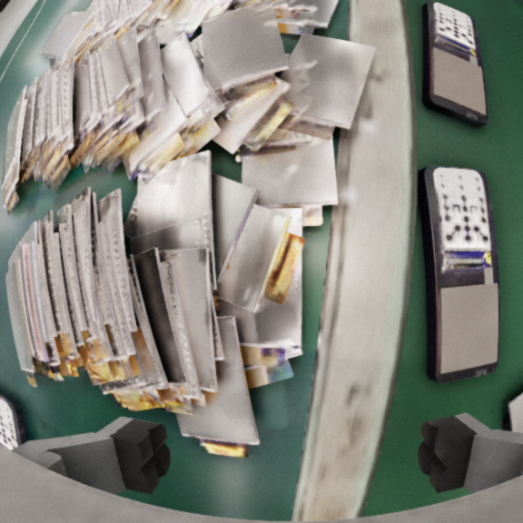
How far are you from the phone assembly at [450, 302]? Measure from the fingertips.
Options: 0.213 m | 0.069 m | 0.121 m | 0.373 m
0.121 m
gap between jaw tips and the surface at [306, 73]?
Options: 0.188 m | 0.282 m
0.188 m
how much distance between gripper fingers and the surface at [1, 161]
Options: 0.187 m | 0.304 m | 0.115 m
0.304 m
Tell the distance of the fingers tips to the surface at [9, 405].
Options: 0.065 m | 0.123 m | 0.235 m | 0.449 m
0.235 m
